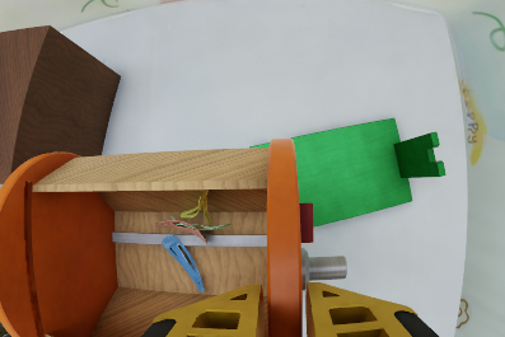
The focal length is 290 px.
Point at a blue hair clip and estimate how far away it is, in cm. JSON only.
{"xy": [168, 243], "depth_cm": 18.6}
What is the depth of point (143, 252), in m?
0.192
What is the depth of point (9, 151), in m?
0.175
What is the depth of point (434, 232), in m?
0.353
